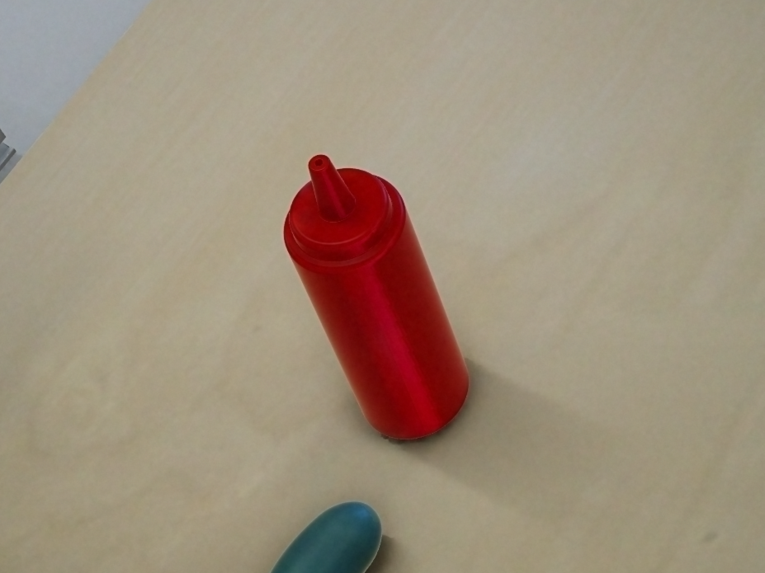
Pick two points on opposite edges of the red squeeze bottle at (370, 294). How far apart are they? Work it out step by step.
True size: about 3.4 cm
Edge pixels: (318, 316), (430, 271)
Size in pixels = sqrt((430 - 318)^2 + (316 - 271)^2) = 121 px
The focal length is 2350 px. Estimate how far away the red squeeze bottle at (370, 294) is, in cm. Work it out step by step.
Depth = focal length * true size / size in pixels = 2350 * 3.4 / 121 = 66.0 cm
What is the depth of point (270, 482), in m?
0.703
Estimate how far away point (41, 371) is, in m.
0.751
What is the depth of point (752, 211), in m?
0.705
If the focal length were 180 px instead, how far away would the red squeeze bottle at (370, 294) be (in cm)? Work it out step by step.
Depth = focal length * true size / size in pixels = 180 * 3.4 / 121 = 5.1 cm
